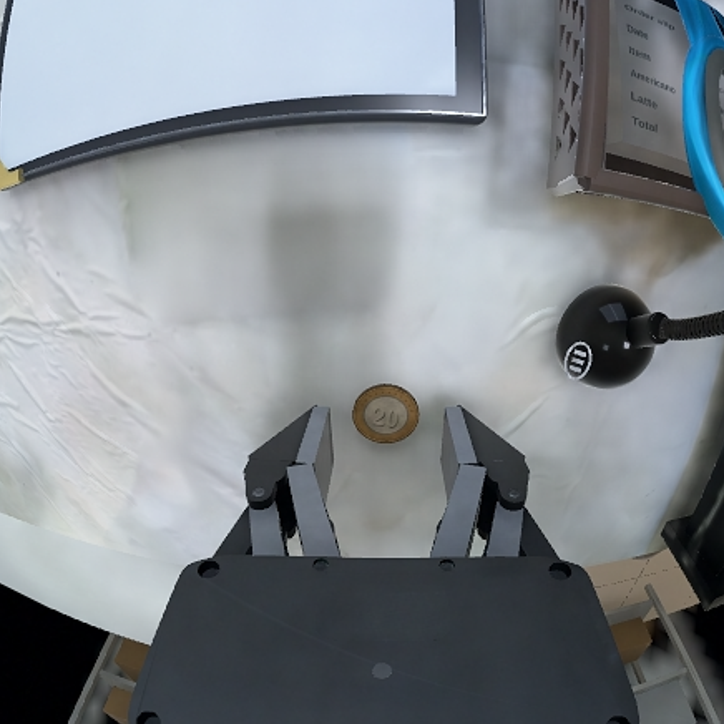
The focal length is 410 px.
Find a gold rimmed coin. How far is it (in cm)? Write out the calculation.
Position in the image: (399, 407)
Endpoints: (352, 413), (419, 413)
Size in the image = 419 - 352 = 67 px
Physical size ≈ 3.0 cm
Distance from the camera = focal length × physical size / size in the image = 410 × 3.0 / 67 = 18.4 cm
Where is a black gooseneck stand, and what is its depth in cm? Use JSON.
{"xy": [608, 341], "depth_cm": 14.0}
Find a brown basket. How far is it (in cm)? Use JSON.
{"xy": [620, 178], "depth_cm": 7.8}
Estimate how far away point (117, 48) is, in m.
0.110
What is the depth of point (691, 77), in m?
0.069
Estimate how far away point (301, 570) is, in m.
0.068
